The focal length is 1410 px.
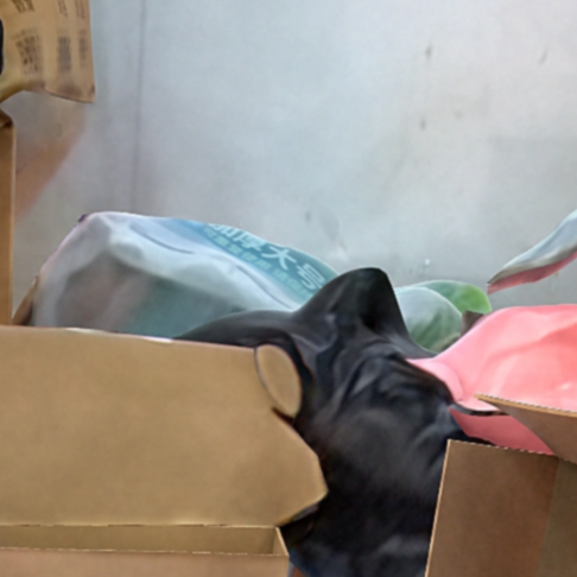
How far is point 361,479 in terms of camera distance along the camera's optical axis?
842mm

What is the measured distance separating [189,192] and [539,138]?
0.296m

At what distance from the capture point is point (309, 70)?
45.62 inches

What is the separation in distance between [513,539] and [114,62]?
63.4 cm

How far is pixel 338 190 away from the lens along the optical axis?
1175 millimetres

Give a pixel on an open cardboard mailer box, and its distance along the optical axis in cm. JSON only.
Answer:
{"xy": [127, 526], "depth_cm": 81.5}

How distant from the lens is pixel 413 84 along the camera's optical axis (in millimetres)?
1151

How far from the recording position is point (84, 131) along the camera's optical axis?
1.190 meters

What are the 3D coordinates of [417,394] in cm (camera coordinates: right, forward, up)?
(7.6, 82.8, -6.3)

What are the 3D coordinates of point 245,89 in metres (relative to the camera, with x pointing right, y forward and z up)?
(-0.036, 1.168, 0.165)

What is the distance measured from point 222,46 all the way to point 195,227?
0.668ft

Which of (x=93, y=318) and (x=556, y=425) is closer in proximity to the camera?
(x=556, y=425)

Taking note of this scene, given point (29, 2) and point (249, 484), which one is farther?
point (29, 2)

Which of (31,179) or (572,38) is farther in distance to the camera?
(31,179)

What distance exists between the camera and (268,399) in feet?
2.846

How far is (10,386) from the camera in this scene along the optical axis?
82.7 cm

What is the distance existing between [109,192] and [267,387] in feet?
1.256

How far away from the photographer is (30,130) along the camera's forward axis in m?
1.195
